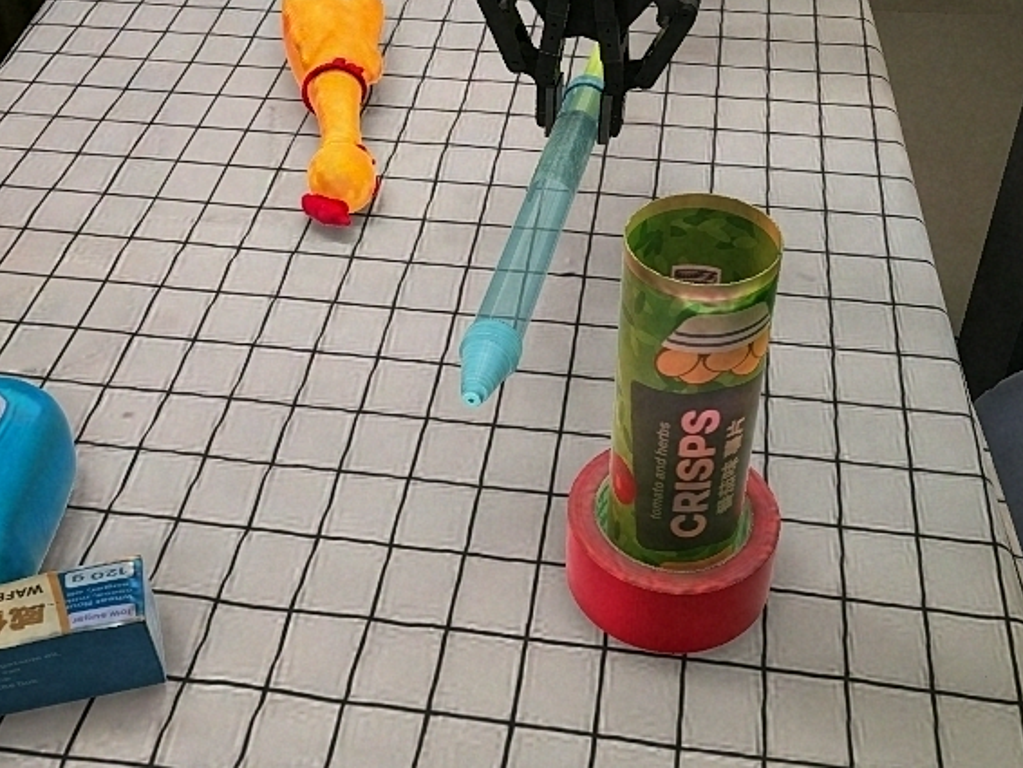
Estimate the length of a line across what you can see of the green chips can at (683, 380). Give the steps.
True size ≈ 6.2 cm
Edges: (614, 375), (760, 386)
Size in the image = √((760 − 614)² + (386 − 375)²) = 146 px
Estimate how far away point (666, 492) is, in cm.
59.4
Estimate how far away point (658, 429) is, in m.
0.57
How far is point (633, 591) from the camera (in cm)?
61.5
